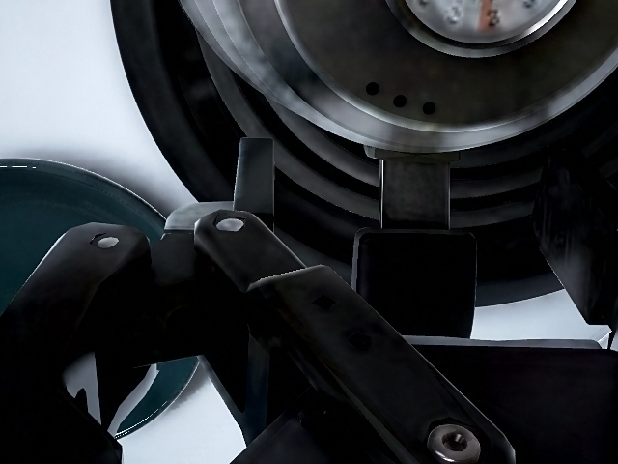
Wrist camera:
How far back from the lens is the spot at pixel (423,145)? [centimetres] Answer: 15.7 centimeters
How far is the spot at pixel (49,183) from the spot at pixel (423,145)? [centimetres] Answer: 16.2 centimeters
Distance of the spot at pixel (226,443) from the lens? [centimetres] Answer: 34.2 centimeters
